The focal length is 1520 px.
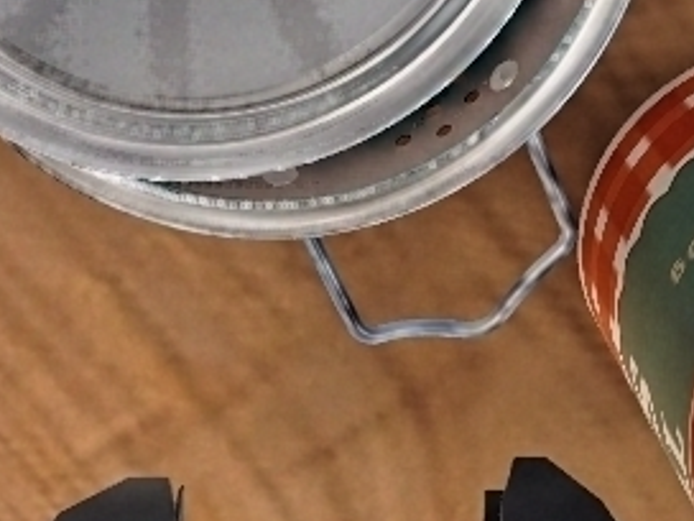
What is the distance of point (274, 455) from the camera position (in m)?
0.262

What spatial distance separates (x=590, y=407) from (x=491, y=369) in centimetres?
1.9

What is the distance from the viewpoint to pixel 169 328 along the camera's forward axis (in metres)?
0.253

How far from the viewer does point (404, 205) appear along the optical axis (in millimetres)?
206

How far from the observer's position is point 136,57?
0.196 m

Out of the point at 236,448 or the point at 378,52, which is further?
the point at 236,448

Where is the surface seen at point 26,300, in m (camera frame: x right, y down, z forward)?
(-0.053, 0.007, 0.250)

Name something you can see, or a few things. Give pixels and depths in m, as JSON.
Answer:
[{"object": "tomato sauce can", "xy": [669, 284], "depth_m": 0.201}]

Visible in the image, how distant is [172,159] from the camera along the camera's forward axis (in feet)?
0.658

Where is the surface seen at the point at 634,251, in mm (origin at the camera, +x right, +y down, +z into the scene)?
(41, -1, 217)

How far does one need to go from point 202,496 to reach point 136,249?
4.7 centimetres

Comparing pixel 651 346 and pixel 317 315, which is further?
pixel 317 315

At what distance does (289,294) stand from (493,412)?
41 millimetres

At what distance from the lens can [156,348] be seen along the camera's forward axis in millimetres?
254

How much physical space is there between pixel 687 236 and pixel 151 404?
0.100 metres

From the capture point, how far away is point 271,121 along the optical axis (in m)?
0.201

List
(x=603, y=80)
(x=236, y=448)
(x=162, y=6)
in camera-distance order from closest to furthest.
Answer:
(x=162, y=6)
(x=603, y=80)
(x=236, y=448)

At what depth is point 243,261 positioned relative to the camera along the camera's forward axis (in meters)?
0.249
